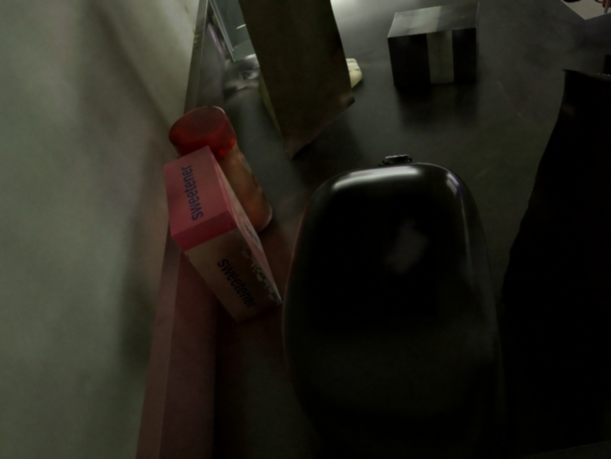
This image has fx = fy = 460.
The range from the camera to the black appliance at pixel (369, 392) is 30 centimeters.
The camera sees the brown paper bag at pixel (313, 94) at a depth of 65 centimeters.
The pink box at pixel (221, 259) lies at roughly 47 centimeters from the camera.
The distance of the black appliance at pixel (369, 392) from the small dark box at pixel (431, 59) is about 58 centimeters.
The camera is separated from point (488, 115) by 66 centimeters.
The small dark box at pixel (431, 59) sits 71 centimeters from the camera.
